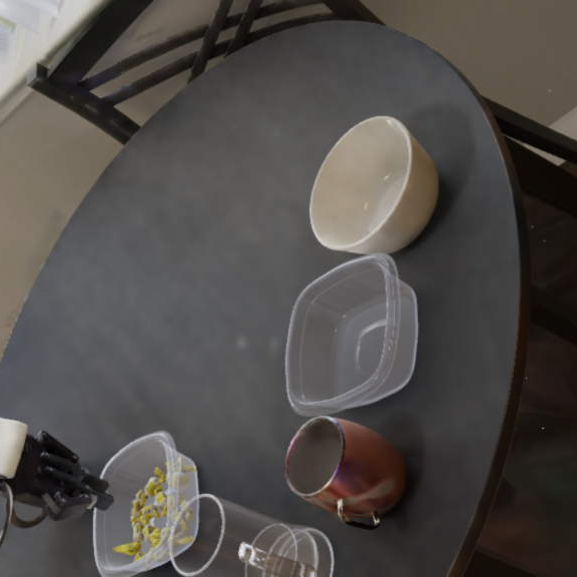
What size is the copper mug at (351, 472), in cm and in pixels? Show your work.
Physical size ≈ 12.6 cm
Edge pixels: (292, 438), (398, 499)
Apparent size = √((398 - 292)² + (499 - 438)²) = 122 px
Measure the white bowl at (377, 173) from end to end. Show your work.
Physical size ≈ 15.6 cm
Edge pixels: (322, 243), (420, 145)
Apparent size = √((420 - 322)² + (243 - 145)²) = 139 px
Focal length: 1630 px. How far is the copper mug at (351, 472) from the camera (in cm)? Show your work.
Distance from the camera = focal length × physical size / apparent size = 1630 × 12.6 / 122 = 168.3 cm
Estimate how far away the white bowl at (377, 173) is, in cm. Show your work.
Distance from the camera = focal length × physical size / apparent size = 1630 × 15.6 / 139 = 182.9 cm
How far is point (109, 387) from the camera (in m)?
2.237
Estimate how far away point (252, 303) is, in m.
2.038
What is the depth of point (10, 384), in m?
2.466
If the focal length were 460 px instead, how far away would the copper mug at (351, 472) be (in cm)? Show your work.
Distance from the camera = focal length × physical size / apparent size = 460 × 12.6 / 122 = 47.5 cm
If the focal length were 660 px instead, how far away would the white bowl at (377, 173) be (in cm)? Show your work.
Distance from the camera = focal length × physical size / apparent size = 660 × 15.6 / 139 = 74.1 cm
